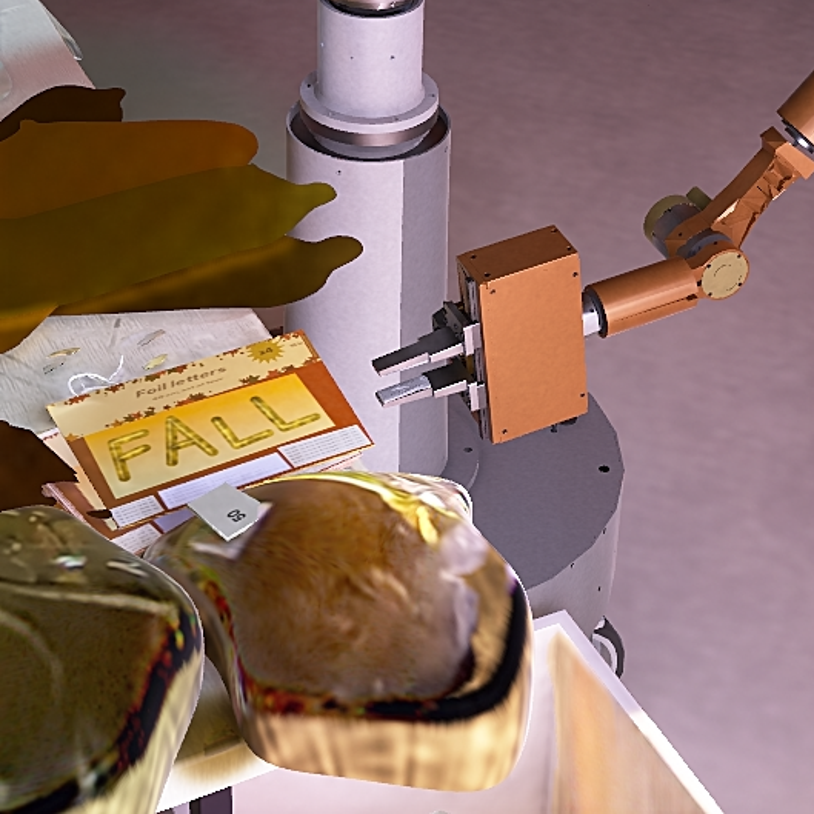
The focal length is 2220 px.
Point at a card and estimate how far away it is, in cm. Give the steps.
Position in the image: (257, 440)
Edges: (81, 468), (336, 384)
Size in the image = √((336 - 81)² + (468 - 384)²) = 268 px
Actual size ≈ 20.1 cm
Distance from the camera = focal length · actual size / size in the image = 2220 · 20.1 / 268 = 166.5 cm
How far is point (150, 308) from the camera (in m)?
1.812
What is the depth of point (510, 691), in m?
1.368
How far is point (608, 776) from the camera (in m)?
2.195
